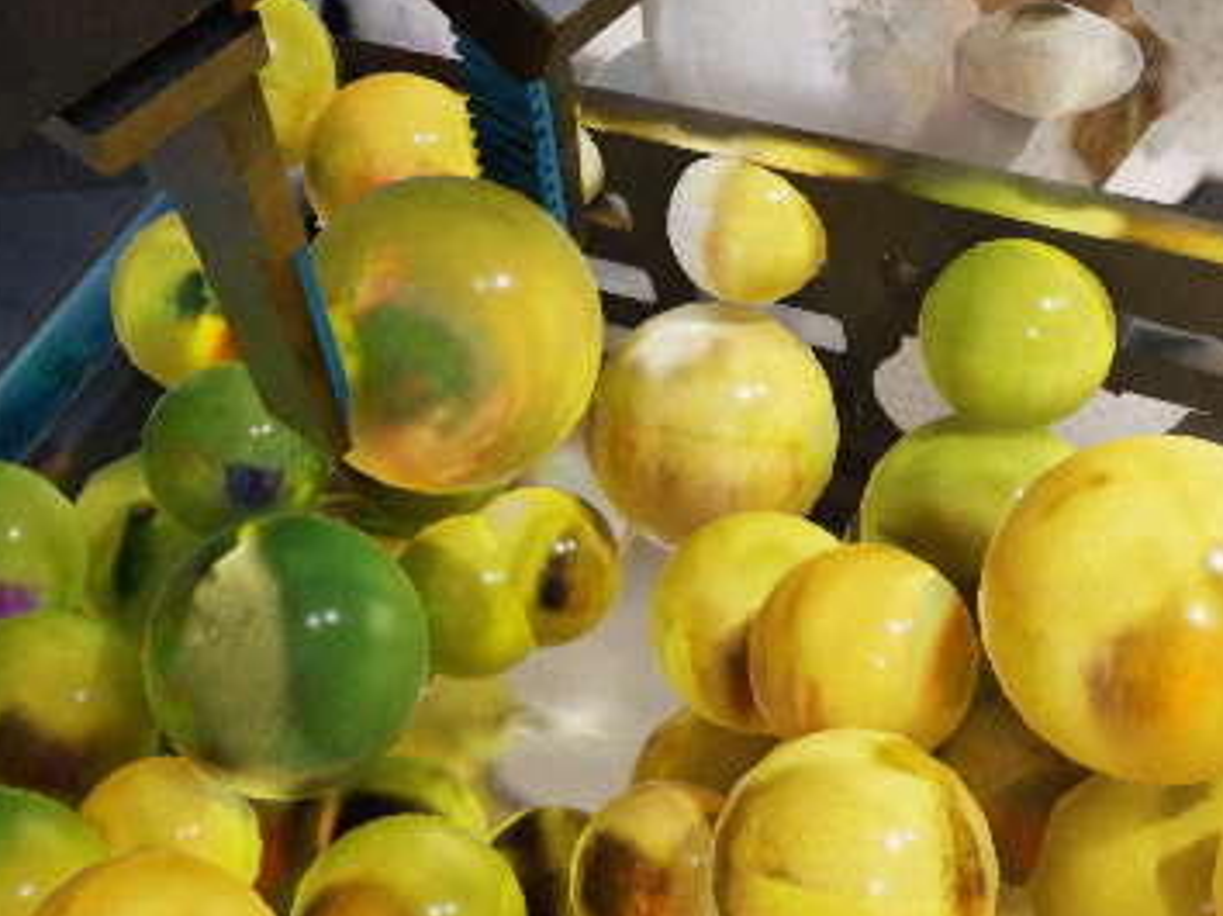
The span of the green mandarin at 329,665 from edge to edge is 59 millimeters.
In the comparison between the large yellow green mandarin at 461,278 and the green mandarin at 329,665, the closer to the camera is the large yellow green mandarin.
